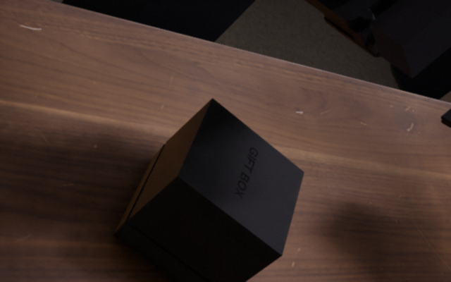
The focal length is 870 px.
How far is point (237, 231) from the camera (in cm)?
55.9
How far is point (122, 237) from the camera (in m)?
0.589
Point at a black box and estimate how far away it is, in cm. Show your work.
Location: (234, 197)
Opposite edges: (180, 259), (266, 141)
Span in the image = √((266 − 180)² + (259 − 141)²) = 146 px
True span ≈ 10.4 cm
Depth = focal length × true span / span in the image = 870 × 10.4 / 146 = 62.0 cm
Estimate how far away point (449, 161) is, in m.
0.949
